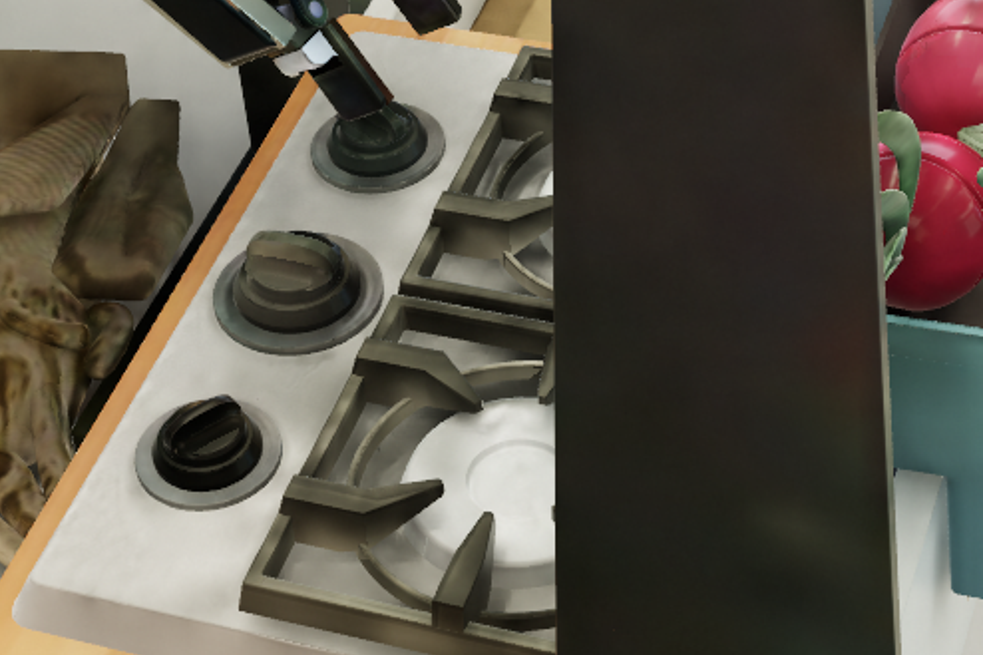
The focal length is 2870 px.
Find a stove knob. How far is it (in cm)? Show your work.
Pixel: (303, 281)
Endpoints: (234, 282), (361, 282)
Size in the image = 361 − 234 = 127 px
Actual size ≈ 4.3 cm
Depth = focal length × actual size / size in the image = 2870 × 4.3 / 127 = 97.2 cm
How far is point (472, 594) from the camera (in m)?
0.856
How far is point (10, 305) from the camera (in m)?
1.757
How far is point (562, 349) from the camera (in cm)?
69.1
